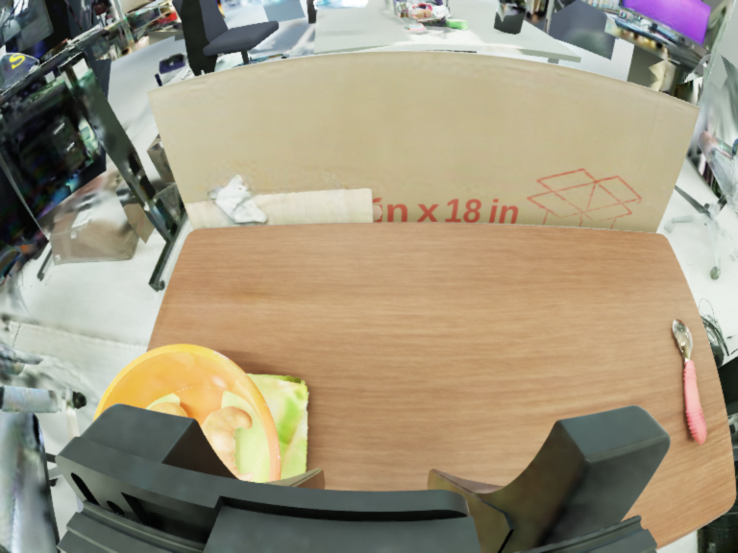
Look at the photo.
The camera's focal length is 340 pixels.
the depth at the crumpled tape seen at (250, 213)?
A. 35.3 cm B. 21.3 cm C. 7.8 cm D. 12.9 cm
A. 35.3 cm
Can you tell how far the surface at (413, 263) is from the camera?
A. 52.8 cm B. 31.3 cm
B. 31.3 cm
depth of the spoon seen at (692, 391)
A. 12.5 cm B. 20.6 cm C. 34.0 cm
B. 20.6 cm
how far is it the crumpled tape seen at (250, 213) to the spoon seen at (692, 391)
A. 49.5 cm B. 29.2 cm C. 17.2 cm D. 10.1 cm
A. 49.5 cm
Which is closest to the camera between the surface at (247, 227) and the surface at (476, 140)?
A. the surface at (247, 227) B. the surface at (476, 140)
B. the surface at (476, 140)
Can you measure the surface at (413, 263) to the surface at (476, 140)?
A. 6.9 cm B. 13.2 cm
B. 13.2 cm
